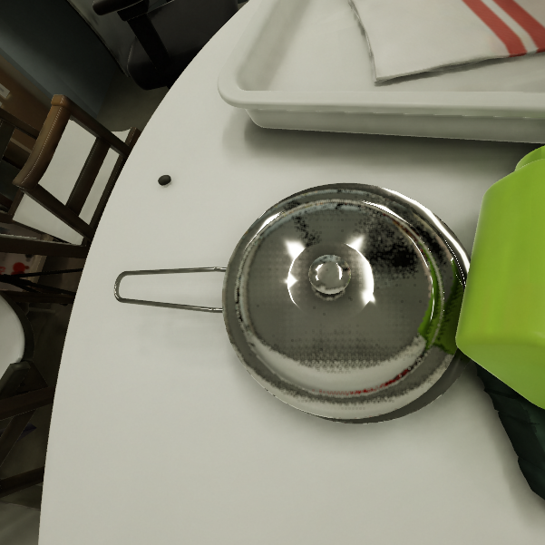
the round metal container at (459, 255) camera range ... 8.0cm
sensor-to-point (232, 153) distance ... 16.6cm
point (454, 401) distance from lens ... 8.9cm
farther item, point (327, 117) vs point (321, 8) ... point (321, 8)
point (166, 449) distance from lens ... 11.0cm
